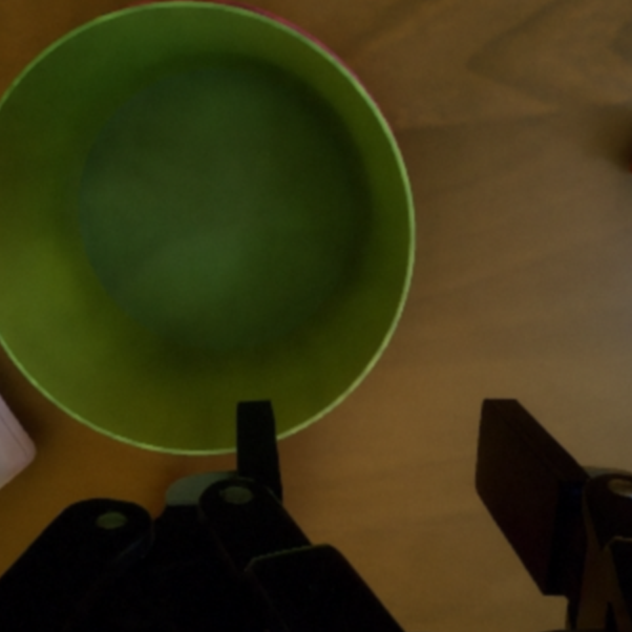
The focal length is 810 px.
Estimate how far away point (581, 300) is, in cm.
25.6
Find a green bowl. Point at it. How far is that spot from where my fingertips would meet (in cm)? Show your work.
Where the fingertips would meet: at (371, 439), depth ~ 17.0 cm
Green bowl: at (249, 197), depth ~ 24.9 cm
Ahead = object depth - fingertip depth = 24.9 - 17.0 = 7.9 cm
Right of the fingertips ~ -2.6 cm
Down from the fingertips ~ -6.0 cm
Distance = sqrt(ahead**2 + right**2 + down**2) = sqrt(7.9**2 + (-2.6)**2 + (-6.0)**2) = 10.3 cm
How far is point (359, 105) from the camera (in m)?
0.208
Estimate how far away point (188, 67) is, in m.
0.242
